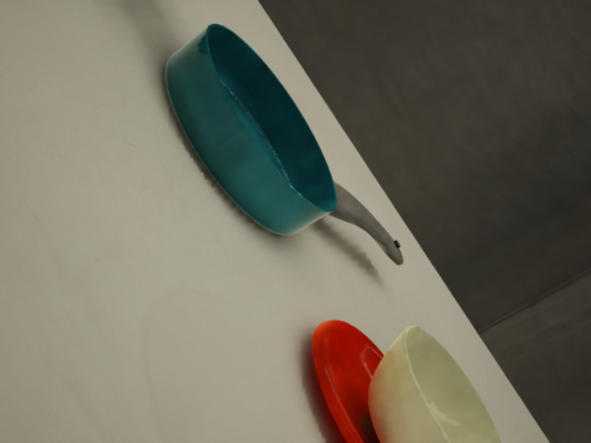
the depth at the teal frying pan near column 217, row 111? 0.409 m
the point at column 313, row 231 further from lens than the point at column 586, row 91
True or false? false
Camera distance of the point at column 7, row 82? 0.306 m
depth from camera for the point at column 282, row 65 0.669 m
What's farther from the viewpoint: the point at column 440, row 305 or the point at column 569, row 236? the point at column 569, row 236
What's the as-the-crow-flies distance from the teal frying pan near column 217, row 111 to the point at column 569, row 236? 0.561 m
